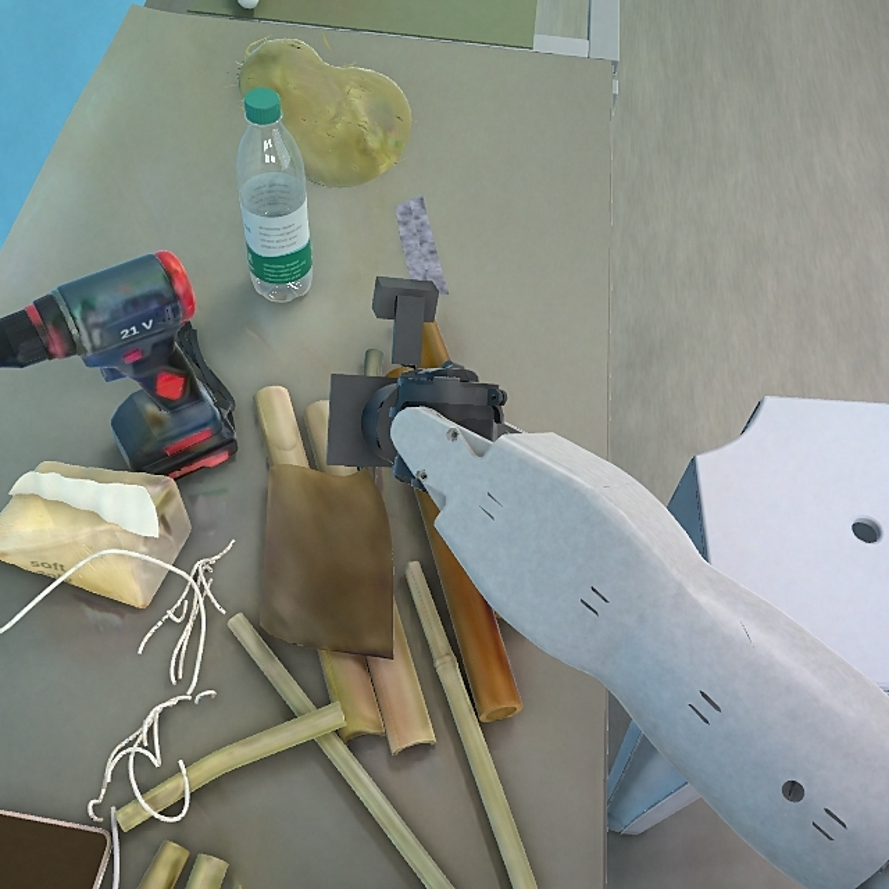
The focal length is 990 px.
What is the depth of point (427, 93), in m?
1.204
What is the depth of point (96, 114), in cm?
113.8
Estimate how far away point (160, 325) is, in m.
0.730
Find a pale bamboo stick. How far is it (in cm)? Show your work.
Position in the image: (281, 742)
Edges: (187, 778), (342, 711)
Size in the image = sqrt((342 - 187)^2 + (778 - 711)^2) = 169 px
True size ≈ 11.9 cm
Distance = focal length * true size / size in the image = 990 * 11.9 / 169 = 69.7 cm
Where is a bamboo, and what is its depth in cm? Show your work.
Position in the image: (343, 682)
Edges: (341, 652), (362, 735)
Size in the image = sqrt((362 - 341)^2 + (735 - 652)^2) = 86 px
True size ≈ 6.7 cm
Distance = focal length * true size / size in the image = 990 * 6.7 / 86 = 77.1 cm
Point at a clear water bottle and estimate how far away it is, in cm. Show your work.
Position in the image: (291, 252)
Edges: (241, 209), (306, 203)
Size in the image = sqrt((306 - 241)^2 + (209 - 203)^2) = 65 px
True size ≈ 5.9 cm
Distance = focal length * true size / size in the image = 990 * 5.9 / 65 = 89.9 cm
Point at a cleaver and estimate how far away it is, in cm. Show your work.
Position in the image: (311, 609)
Edges: (263, 559), (393, 563)
Size in the image = sqrt((393 - 263)^2 + (563 - 559)^2) = 130 px
True size ≈ 10.6 cm
Distance = focal length * true size / size in the image = 990 * 10.6 / 130 = 80.7 cm
